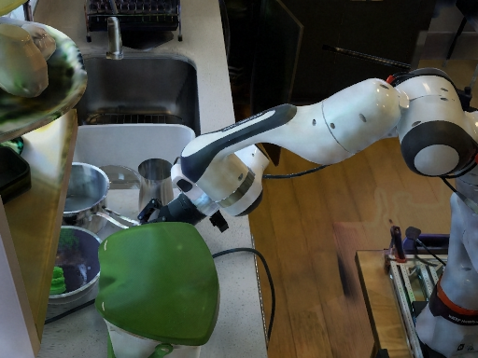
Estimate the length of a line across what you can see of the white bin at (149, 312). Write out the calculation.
Real span ≈ 20.8 cm
Opposite edges: (98, 289), (220, 289)
Span in pixels = 220 - 98 = 122 px
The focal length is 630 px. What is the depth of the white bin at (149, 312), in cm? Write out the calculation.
Depth = focal length · real span / span in pixels = 630 · 20.8 / 122 = 107.4 cm
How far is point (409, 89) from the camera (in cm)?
106.1
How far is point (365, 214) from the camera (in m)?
2.898
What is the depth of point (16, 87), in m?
0.741
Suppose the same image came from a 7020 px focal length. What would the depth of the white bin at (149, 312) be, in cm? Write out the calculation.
Depth = focal length · real span / span in pixels = 7020 · 20.8 / 122 = 1196.9 cm
